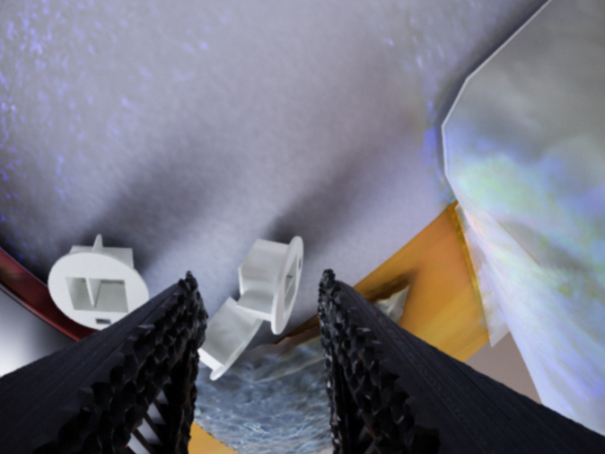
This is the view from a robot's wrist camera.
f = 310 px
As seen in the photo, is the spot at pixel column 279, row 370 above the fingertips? no
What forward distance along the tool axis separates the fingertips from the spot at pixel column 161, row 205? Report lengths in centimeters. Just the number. 2
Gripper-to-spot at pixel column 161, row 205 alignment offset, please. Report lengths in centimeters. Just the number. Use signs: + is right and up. -3, +2
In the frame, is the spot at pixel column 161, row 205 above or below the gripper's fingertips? above
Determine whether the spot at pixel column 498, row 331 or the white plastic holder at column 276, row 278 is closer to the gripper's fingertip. white plastic holder at column 276, row 278
